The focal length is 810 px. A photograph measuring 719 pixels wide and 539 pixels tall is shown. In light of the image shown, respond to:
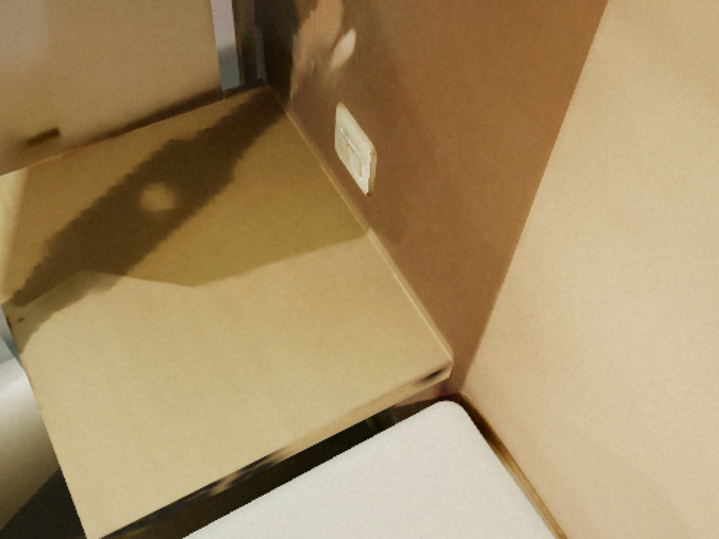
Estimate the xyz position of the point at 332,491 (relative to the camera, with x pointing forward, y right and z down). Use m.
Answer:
(0.834, -0.027, 0.225)

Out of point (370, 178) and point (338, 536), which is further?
point (370, 178)

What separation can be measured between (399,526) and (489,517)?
92 millimetres

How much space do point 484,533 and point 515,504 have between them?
4.5cm

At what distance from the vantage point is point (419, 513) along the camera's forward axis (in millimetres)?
826

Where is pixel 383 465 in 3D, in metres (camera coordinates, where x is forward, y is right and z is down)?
(0.851, 0.025, 0.204)

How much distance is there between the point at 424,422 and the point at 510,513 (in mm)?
129

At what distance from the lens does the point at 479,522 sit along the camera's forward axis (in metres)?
0.82

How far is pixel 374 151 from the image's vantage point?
0.88m

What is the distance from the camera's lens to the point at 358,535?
0.81m

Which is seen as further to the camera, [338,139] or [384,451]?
[338,139]

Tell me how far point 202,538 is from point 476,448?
11.48 inches

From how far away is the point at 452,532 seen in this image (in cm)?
81.7

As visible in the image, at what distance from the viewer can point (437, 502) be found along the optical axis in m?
0.83

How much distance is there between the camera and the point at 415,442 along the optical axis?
2.842 ft

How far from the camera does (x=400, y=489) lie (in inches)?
33.02

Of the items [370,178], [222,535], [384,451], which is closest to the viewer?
[222,535]

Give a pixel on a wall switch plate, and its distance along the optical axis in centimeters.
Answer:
(344, 120), 91.6 centimeters
